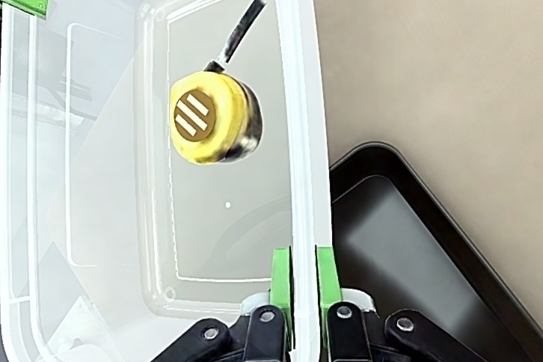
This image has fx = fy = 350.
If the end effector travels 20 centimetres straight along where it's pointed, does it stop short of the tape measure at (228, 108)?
Nope.

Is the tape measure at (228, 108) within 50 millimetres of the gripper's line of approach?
Nope.

